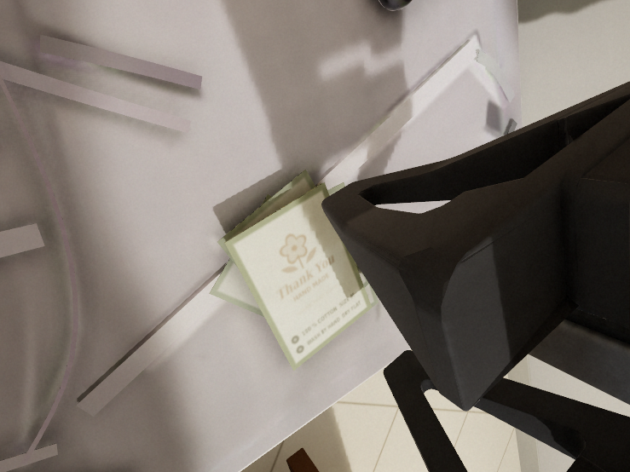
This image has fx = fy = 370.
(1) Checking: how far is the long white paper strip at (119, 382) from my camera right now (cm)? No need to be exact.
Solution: Approx. 13 cm
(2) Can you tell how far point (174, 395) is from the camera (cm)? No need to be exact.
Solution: Approx. 14 cm
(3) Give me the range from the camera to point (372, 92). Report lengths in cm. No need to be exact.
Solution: Approx. 16 cm
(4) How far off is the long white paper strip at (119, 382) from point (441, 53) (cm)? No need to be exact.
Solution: Approx. 19 cm
